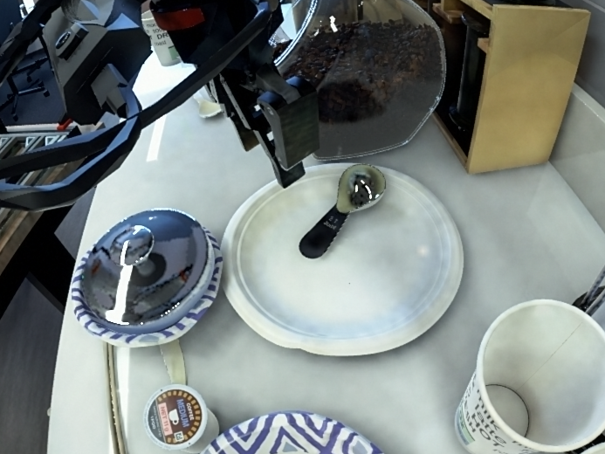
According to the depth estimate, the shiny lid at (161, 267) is 12.6 inches from the camera.
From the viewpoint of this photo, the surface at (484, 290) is 13.0 inches away.
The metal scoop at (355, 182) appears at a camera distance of 16.4 inches.
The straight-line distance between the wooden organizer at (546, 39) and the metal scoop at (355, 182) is 9.9 inches.
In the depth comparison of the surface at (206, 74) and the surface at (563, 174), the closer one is the surface at (206, 74).
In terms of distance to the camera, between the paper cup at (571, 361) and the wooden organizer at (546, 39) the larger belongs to the wooden organizer.
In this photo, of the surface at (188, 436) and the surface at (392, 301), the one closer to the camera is the surface at (188, 436).
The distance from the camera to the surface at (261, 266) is 14.7 inches.
